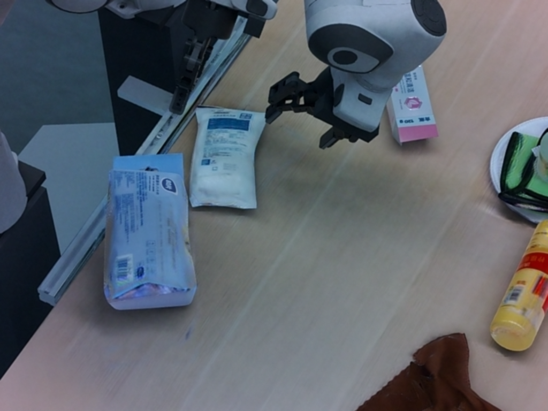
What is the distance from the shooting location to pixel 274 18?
2707 mm

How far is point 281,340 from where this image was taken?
92.75 inches

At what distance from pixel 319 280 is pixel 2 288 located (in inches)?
18.90

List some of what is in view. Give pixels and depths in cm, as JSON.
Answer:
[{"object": "white plastic pack", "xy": [230, 177], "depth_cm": 248.1}]

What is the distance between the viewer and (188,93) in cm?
245.9

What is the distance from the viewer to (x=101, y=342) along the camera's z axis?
235.9 cm

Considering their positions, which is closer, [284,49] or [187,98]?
[187,98]

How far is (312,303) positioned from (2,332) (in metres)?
0.539

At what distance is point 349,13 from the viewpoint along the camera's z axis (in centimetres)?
217.2

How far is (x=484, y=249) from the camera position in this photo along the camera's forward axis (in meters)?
2.438

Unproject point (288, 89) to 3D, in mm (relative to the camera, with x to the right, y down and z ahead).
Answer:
(20, -162, 2357)

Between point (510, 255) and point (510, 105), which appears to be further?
point (510, 105)

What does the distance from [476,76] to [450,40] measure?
82 mm

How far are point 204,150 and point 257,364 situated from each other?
0.359 meters

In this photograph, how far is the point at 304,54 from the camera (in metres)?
2.661

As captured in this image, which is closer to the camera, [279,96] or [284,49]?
[279,96]

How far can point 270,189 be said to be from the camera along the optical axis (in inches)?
98.76

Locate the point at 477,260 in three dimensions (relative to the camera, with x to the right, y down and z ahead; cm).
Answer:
(29.1, 7.8, 242.7)
